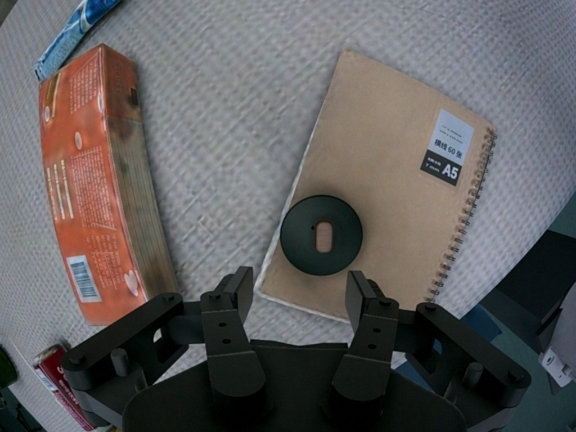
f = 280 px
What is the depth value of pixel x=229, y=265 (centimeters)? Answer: ~23.5 cm
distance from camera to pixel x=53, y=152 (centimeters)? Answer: ~17.3 cm
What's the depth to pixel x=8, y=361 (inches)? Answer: ~11.3 in
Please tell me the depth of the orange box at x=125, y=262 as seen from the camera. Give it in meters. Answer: ~0.184 m
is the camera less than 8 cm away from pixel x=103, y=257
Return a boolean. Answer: false
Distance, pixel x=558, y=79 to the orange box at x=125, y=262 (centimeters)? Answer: ~46.5 cm
